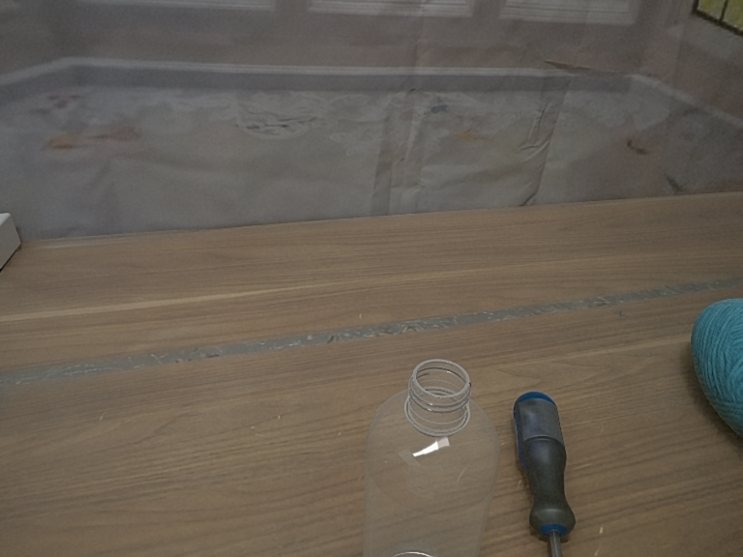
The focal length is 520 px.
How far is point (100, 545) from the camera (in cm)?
32.8
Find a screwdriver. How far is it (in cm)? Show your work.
Location: (549, 457)
Edges: (526, 477), (564, 471)
Size in the image = √((564 - 526)² + (477 - 471)²) = 38 px
Physical size ≈ 2.6 cm
Distance = focal length · physical size / size in the image = 520 · 2.6 / 38 = 35.6 cm
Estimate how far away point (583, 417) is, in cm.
43.3
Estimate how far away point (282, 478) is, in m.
0.37
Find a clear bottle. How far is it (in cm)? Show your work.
Location: (436, 513)
Edges: (364, 457), (500, 460)
Size in the image = √((500 - 364)² + (460 - 457)²) = 136 px
Physical size ≈ 5.9 cm
Distance = focal length · physical size / size in the image = 520 · 5.9 / 136 = 22.6 cm
